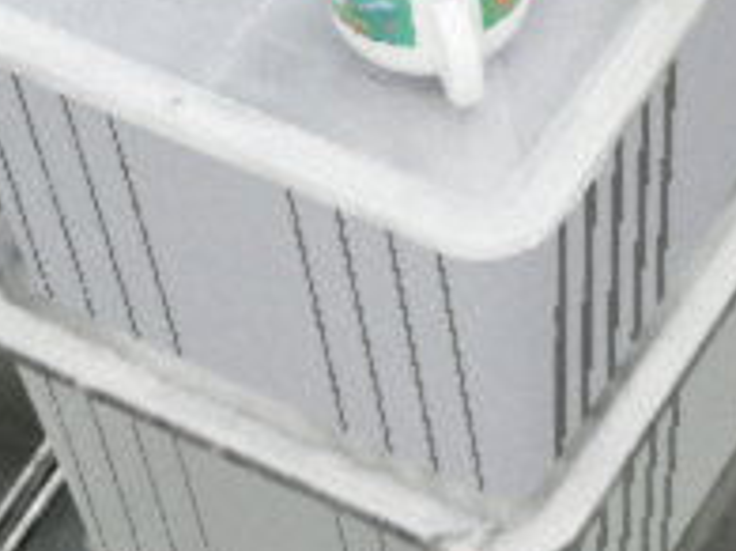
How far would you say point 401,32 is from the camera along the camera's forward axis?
206.9 centimetres

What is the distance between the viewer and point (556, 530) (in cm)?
229.7

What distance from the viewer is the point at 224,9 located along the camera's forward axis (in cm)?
217.2

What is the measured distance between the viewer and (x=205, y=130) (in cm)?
210.0

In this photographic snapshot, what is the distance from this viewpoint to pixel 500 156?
82.06 inches

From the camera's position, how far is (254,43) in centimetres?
215.4
